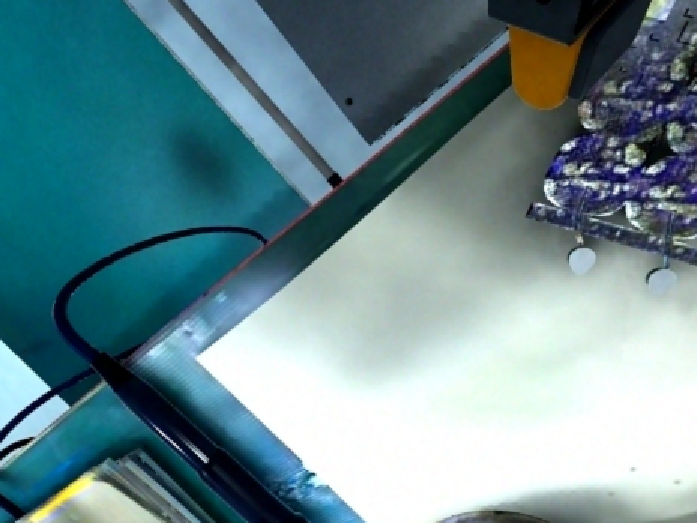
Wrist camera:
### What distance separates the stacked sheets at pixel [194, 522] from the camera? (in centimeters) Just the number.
21.0

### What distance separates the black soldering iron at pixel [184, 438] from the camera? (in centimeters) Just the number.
18.6

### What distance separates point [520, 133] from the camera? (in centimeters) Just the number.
12.9

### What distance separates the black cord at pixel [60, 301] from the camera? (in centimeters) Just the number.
18.9

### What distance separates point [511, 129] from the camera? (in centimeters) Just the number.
12.9

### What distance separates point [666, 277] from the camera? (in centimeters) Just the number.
12.6

